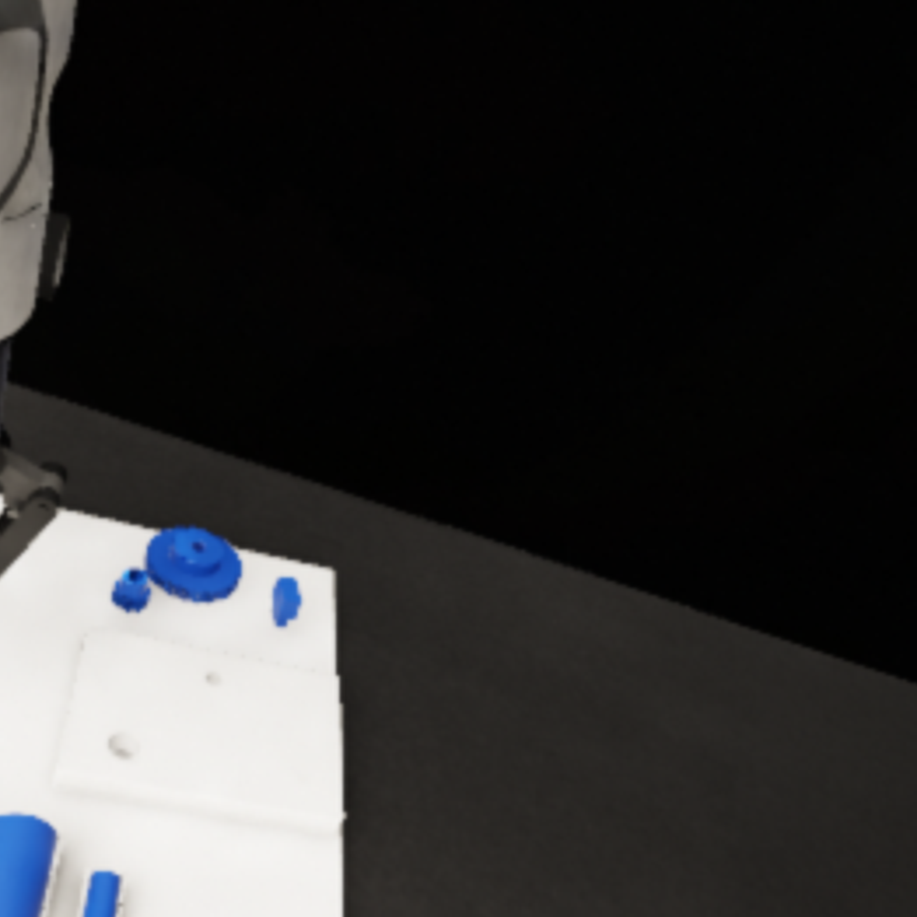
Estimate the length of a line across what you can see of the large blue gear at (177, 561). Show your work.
Actual span ≈ 6.3 cm
Endpoints: (143, 553), (241, 577)
Span in the image = √((241 − 143)² + (577 − 553)²) = 101 px
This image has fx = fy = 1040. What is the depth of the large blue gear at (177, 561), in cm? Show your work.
Distance from the camera = focal length × actual span / span in the image = 1040 × 6.3 / 101 = 64.9 cm
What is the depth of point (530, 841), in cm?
59.8
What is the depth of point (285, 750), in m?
0.567
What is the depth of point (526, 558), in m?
0.801
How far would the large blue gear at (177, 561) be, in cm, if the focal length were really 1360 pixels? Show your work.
Distance from the camera = focal length × actual span / span in the image = 1360 × 6.3 / 101 = 84.8 cm
